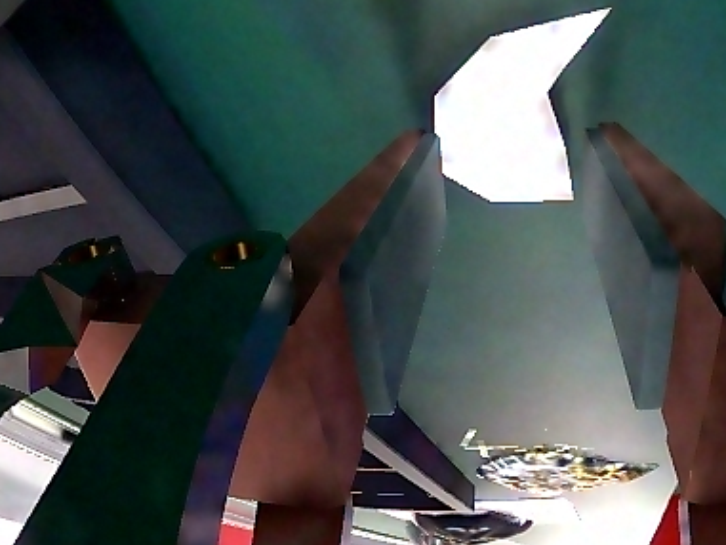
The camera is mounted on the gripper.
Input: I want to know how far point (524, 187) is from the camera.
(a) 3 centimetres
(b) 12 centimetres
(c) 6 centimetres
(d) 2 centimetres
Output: b
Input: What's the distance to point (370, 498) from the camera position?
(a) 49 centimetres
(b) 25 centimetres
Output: a
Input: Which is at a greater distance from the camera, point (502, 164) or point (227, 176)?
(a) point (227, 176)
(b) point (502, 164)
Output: a
